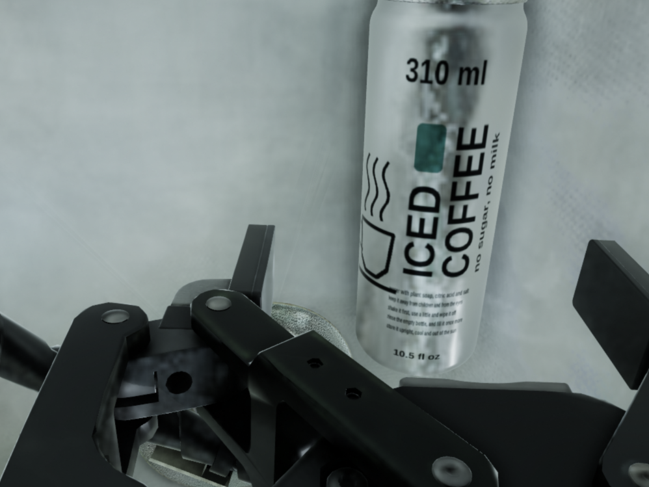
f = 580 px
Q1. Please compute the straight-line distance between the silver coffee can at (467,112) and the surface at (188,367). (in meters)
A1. around 0.136 m

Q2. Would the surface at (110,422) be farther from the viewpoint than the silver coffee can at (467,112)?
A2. no

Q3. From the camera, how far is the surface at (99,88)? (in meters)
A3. around 0.209 m

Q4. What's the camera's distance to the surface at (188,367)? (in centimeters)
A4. around 11.0 cm

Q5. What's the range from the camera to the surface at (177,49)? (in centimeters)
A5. around 21.2 cm

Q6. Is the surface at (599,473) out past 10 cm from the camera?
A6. no

